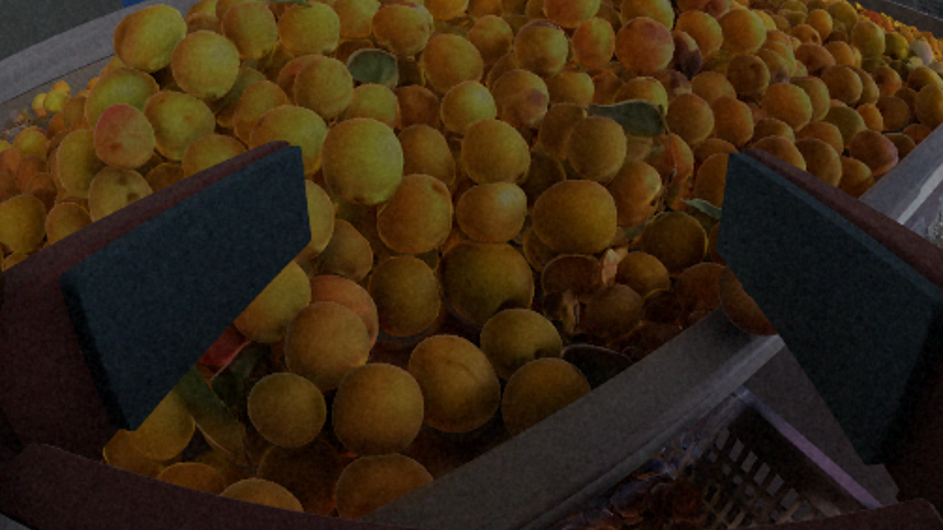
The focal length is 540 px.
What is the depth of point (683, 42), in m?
0.326
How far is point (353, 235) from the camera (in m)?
0.245
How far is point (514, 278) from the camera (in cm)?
25.1
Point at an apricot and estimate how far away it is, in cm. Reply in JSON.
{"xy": [437, 364], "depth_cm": 20.6}
